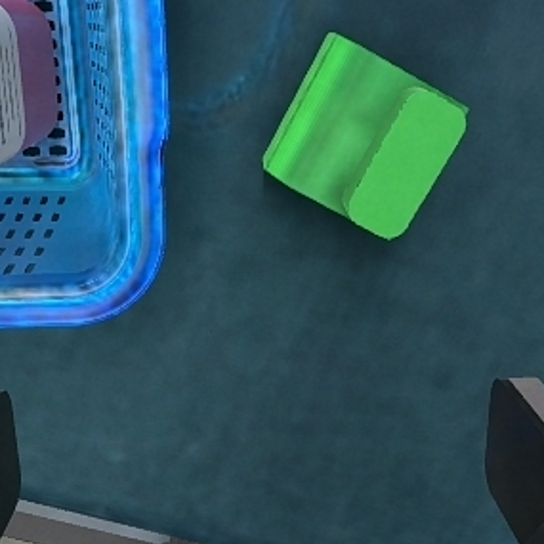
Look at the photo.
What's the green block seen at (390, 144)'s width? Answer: 69 mm
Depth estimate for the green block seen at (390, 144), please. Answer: 325 mm
